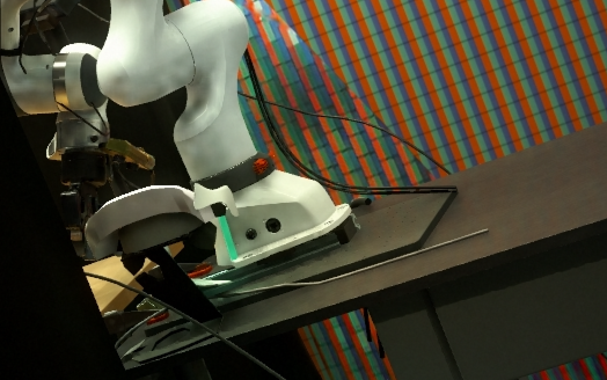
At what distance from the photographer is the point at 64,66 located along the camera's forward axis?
324.1 cm

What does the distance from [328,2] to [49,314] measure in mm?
1456

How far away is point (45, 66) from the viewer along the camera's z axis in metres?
3.249

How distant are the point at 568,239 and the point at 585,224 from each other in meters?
0.031

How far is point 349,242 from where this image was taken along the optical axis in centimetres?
304.3

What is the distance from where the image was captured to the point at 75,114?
3262 millimetres

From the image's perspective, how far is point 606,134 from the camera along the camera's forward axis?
3128 millimetres

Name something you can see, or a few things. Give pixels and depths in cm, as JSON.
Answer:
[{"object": "white curved shell", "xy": [134, 226], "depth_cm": 291.2}]

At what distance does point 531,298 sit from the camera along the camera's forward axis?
275.8cm

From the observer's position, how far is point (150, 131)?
12.588 ft

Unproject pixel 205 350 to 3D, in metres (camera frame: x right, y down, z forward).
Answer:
(-0.138, 0.227, 2.830)

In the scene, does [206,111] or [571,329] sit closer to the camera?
[571,329]

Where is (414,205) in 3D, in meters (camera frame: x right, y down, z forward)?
(0.172, 0.024, 3.119)

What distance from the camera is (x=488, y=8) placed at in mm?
3719

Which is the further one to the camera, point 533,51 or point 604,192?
point 533,51

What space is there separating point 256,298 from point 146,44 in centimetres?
41.2

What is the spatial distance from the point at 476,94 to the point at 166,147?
0.602 m

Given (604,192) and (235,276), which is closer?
(604,192)
